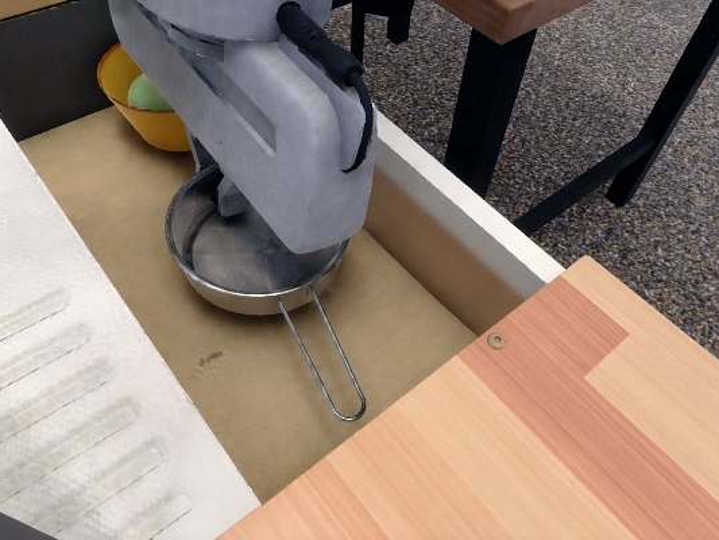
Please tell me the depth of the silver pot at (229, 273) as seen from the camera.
Roughly 324 mm
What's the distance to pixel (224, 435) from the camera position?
Roughly 292 mm
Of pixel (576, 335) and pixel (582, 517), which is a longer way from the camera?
Pixel (576, 335)
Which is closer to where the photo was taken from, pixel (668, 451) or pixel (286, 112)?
Pixel (668, 451)
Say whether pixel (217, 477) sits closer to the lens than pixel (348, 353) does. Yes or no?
Yes
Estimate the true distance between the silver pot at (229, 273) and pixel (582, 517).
Roughly 218 mm
